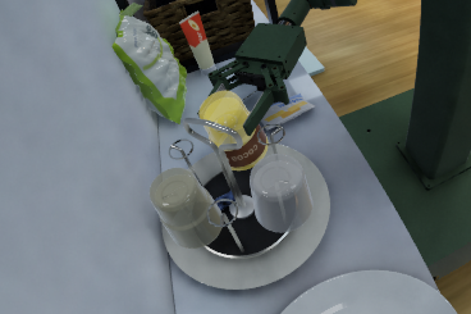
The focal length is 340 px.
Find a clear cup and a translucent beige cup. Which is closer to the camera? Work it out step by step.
Clear cup: at (286, 198), depth ≈ 37.4 cm
Translucent beige cup: at (191, 221), depth ≈ 42.7 cm
Comparison: 37.4 < 42.7
Answer: clear cup
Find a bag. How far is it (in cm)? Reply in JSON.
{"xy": [138, 36], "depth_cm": 67.2}
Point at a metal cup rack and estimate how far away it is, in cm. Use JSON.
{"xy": [242, 228], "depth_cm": 49.4}
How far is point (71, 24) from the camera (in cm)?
43.9
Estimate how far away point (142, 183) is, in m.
0.53
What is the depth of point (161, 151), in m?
0.71
